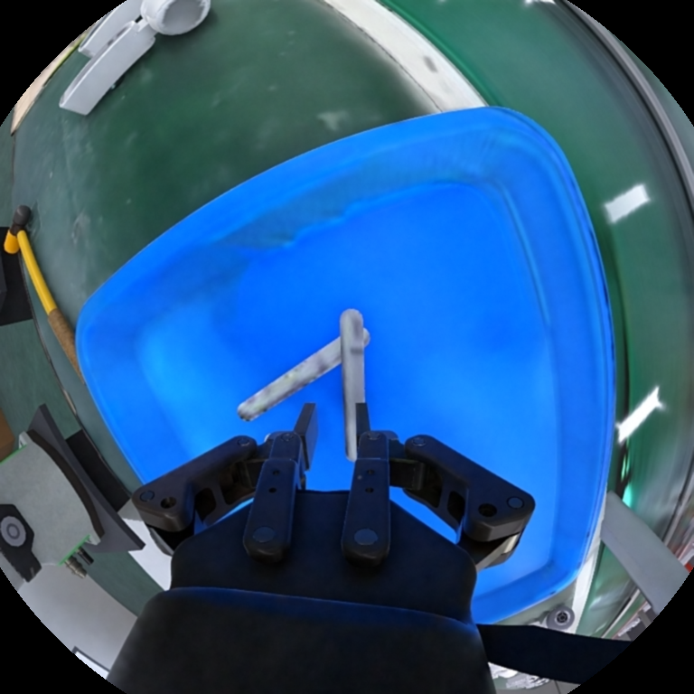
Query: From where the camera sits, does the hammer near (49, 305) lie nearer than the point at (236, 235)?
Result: nope
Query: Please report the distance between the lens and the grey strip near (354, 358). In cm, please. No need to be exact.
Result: 16cm
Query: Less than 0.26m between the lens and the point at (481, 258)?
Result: yep
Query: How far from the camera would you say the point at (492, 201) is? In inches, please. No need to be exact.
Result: 6in
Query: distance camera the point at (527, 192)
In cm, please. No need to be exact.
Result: 13cm
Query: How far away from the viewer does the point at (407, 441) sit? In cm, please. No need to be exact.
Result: 11cm
